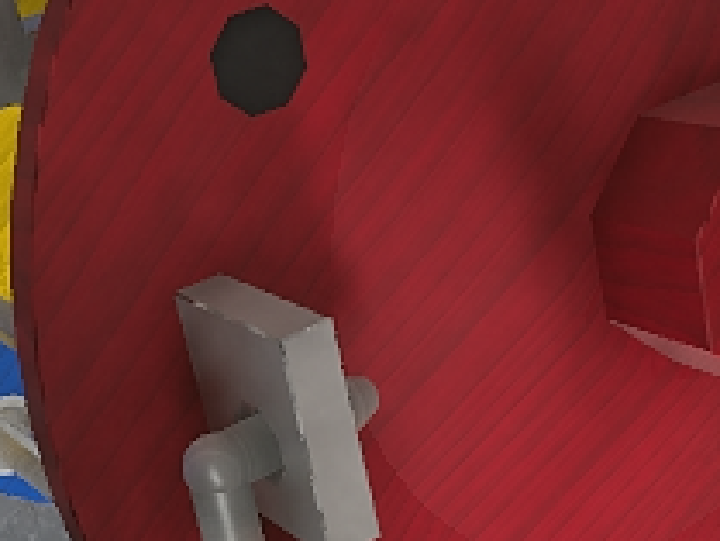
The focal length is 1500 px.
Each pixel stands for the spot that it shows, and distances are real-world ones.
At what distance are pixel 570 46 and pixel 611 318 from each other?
33 mm

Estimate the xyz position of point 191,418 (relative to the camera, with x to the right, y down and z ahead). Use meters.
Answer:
(-0.018, 0.016, 0.161)

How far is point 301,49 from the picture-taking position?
16.0 cm

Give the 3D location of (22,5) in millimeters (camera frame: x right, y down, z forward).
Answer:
(-56, -44, 249)

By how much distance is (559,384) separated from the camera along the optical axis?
0.180 m

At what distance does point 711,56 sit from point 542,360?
42 mm

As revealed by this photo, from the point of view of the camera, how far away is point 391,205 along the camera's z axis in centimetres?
16.7

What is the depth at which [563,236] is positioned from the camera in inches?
6.83

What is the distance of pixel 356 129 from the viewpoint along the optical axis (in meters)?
0.165

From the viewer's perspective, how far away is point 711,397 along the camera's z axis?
19.5 centimetres

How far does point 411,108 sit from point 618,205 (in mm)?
27

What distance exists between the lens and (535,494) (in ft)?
0.614

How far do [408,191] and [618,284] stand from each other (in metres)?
0.028

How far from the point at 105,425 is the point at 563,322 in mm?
55

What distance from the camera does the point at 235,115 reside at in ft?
0.514

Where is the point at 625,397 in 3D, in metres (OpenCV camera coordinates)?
(0.033, 0.016, 0.185)

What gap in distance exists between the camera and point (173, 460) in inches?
6.33
